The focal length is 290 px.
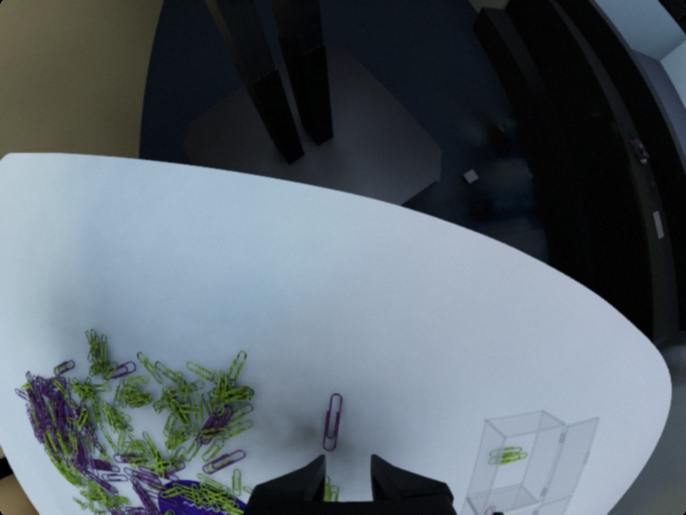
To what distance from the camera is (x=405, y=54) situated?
1.044 metres

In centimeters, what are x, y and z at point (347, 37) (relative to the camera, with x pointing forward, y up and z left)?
(105.7, 98.3, -1.8)

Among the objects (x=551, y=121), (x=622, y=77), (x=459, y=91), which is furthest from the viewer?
(x=459, y=91)

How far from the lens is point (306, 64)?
0.436m

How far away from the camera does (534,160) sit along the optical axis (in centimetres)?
97.6

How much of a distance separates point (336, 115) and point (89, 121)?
34.82 inches

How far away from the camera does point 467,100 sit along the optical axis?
101.9cm

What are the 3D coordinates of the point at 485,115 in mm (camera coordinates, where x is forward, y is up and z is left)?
(1012, 580, -584)

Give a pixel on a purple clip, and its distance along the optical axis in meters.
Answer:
(336,434), 0.185 meters

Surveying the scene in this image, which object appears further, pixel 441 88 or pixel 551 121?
pixel 441 88

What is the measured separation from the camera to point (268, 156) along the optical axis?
75.4 centimetres

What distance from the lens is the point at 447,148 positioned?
0.997 metres

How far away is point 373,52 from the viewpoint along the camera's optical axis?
1.046 m

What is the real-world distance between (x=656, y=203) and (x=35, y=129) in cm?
187.3

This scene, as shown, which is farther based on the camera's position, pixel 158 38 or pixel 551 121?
pixel 158 38

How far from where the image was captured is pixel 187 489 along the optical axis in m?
0.181

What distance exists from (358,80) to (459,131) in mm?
466

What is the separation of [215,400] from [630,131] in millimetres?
1199
